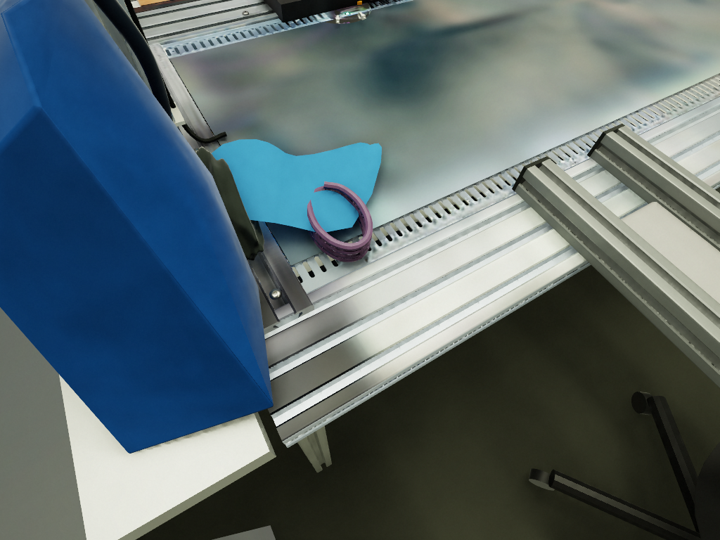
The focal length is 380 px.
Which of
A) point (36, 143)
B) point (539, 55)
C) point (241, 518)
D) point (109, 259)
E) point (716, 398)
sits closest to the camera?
point (36, 143)

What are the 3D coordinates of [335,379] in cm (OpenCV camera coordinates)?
(-1.8, 7.9, 27.3)

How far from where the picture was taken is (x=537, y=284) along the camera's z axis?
1.034 feet

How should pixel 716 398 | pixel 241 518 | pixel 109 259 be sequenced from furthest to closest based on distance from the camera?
pixel 716 398, pixel 241 518, pixel 109 259

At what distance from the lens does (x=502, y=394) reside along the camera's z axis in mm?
1022

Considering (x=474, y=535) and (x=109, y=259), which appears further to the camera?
(x=474, y=535)

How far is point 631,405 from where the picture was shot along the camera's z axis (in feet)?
3.352

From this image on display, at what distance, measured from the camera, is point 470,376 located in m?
1.044

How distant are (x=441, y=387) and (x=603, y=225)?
0.789 m

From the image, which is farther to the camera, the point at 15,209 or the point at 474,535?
the point at 474,535

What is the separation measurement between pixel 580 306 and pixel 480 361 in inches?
15.39

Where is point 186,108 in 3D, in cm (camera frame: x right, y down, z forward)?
(-19.1, -17.7, 41.5)

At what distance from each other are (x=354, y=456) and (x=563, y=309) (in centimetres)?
76.8

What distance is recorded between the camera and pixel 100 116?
0.166m

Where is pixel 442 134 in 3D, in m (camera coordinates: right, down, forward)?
(0.090, -0.147, 0.411)

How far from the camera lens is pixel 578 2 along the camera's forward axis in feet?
1.965

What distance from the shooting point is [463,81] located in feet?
1.532

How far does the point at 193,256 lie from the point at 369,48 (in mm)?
426

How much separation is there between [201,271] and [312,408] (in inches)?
4.70

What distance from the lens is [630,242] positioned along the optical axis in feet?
1.014

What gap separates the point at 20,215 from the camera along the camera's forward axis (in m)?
0.158

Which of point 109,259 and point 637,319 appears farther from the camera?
point 637,319

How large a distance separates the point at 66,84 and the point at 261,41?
0.405 metres
